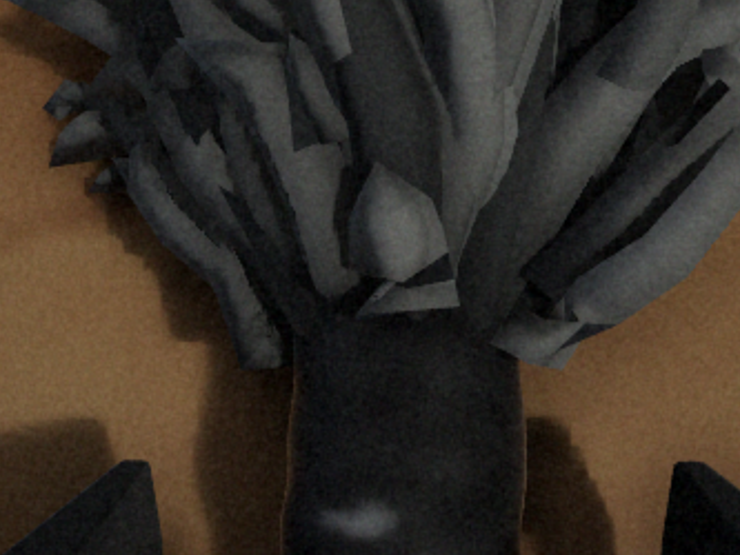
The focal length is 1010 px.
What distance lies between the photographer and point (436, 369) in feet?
0.316

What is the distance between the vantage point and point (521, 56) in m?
0.091

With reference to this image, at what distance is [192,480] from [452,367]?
46 millimetres

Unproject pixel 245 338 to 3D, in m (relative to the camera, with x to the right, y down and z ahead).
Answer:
(-0.013, 0.006, 0.107)

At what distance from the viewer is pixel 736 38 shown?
98mm

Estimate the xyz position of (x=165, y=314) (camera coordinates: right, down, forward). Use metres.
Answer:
(-0.027, 0.005, 0.135)

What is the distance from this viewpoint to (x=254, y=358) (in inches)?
4.18

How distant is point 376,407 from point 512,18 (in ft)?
0.125

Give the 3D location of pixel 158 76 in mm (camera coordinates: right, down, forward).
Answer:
(-22, -21, 102)

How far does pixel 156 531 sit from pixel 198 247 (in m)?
0.031

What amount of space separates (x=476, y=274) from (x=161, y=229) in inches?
1.52

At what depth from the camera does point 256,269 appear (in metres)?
0.104

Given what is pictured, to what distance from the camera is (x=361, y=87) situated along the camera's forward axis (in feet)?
0.286

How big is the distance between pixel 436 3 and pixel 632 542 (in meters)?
0.072

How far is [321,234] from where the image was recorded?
0.311 ft

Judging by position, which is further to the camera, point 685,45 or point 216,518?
point 216,518

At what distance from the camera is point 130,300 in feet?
0.446

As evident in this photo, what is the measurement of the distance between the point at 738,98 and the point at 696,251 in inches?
0.59

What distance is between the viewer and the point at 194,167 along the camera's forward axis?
103mm
